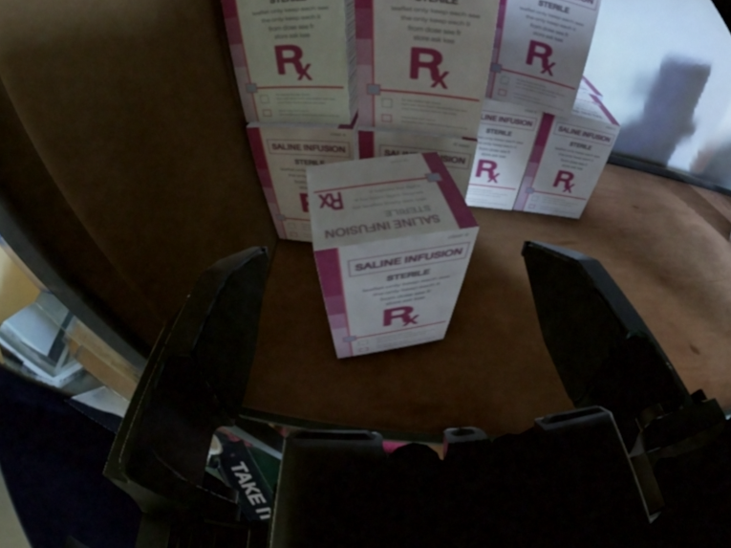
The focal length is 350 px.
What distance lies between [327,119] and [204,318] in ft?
0.59

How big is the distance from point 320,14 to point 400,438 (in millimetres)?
250

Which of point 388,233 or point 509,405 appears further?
point 509,405

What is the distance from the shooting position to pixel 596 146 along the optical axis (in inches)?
9.69

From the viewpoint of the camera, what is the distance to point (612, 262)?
279 millimetres

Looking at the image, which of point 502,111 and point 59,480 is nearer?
point 502,111

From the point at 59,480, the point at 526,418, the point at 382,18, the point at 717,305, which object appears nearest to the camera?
the point at 382,18

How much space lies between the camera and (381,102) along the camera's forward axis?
0.634 ft

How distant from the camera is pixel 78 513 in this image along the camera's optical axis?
0.893ft

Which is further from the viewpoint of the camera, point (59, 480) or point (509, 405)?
point (59, 480)

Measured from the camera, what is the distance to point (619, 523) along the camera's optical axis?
0.066ft

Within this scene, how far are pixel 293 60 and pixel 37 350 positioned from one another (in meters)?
1.38

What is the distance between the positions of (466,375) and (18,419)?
1.979 ft

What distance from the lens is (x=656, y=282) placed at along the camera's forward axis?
26.2cm

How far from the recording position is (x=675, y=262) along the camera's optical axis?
0.903 ft

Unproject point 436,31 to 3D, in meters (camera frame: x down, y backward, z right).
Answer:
(-0.126, -0.152, 0.037)

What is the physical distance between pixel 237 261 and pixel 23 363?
145.2 cm

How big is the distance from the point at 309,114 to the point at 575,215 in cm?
27.3

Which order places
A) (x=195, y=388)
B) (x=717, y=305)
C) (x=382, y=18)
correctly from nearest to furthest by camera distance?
1. (x=195, y=388)
2. (x=382, y=18)
3. (x=717, y=305)

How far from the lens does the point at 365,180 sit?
175 mm

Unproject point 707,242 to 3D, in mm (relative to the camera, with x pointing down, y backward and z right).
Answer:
(-33, -291, 424)

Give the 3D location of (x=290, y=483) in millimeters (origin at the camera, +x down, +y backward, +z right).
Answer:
(18, -27, -7)

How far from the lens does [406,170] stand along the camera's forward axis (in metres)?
0.18
